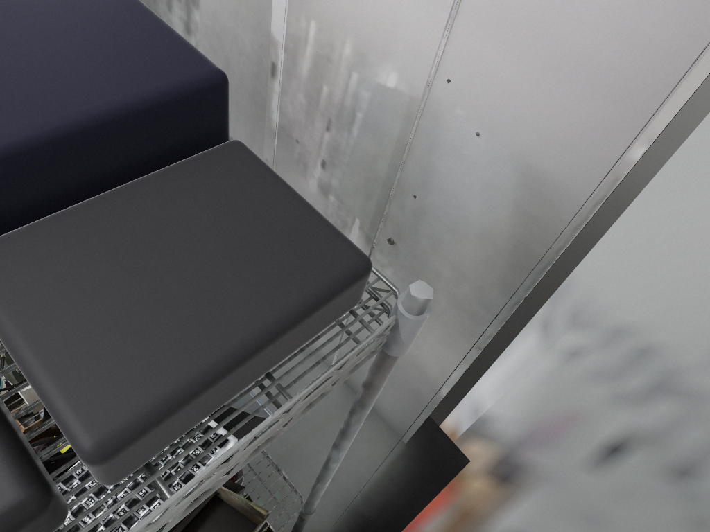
what is distance between the point at (193, 3) and the grey case at (256, 282)
[A] 47.6 cm [B] 98.9 cm [C] 142.5 cm [D] 68.6 cm
C
what depth is the grey case at (256, 282) at
[A] 58.0 cm [B] 84.5 cm [C] 39.8 cm [D] 123.2 cm
C
Is distance camera to the point at (240, 287) smaller than 90 cm?
[A] Yes [B] No
A
Estimate how far from the lens the point at (193, 3) is.
[A] 568.8 cm [B] 292.8 cm [C] 77.6 cm [D] 150.7 cm
D
